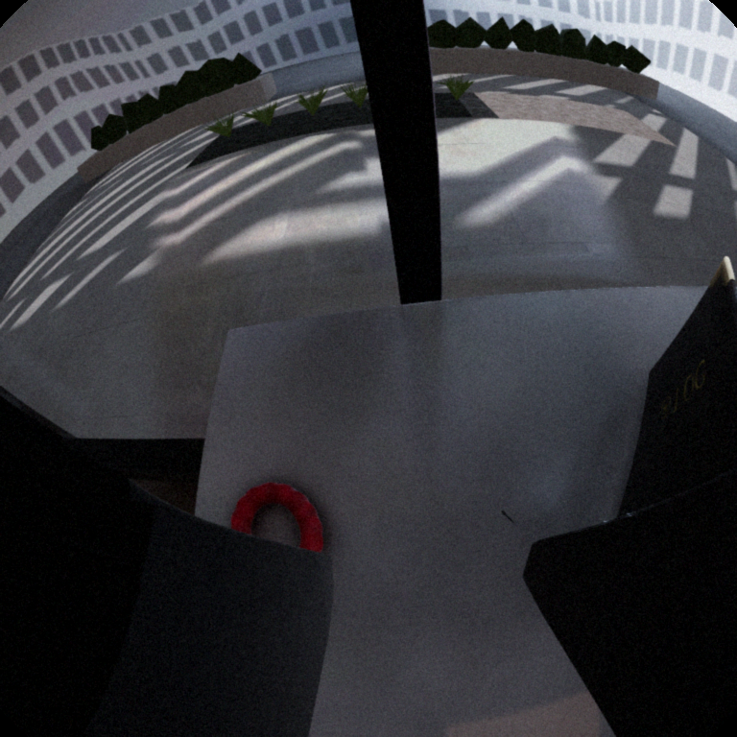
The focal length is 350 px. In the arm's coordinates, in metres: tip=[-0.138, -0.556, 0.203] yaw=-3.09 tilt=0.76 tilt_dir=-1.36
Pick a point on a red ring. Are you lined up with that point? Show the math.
Red ring: at (308, 540)
Spot straight below the gripper: (428, 567)
Gap right in the picture ≈ -0.083 m
Gap up in the picture ≈ 0.020 m
Picture right, in the arm's axes = (cos(yaw), sin(yaw)) = (cos(-3.09), sin(-3.09)) = (-0.999, -0.052)
Picture up, in the arm's axes = (-sin(yaw), cos(yaw)) = (0.052, -0.999)
Move = gap right · picture right + gap up · picture up = -0.083 · (-0.999, -0.052) + 0.020 · (0.052, -0.999) = (0.084, -0.016) m
Goal = tip + move = (-0.138, -0.556) + (0.084, -0.016) = (-0.054, -0.572) m
Length of the move = √(0.084² + (-0.016)²) = 0.086 m
Lined up (within 0.02 m)? 0.086 ≥ 0.02, so no
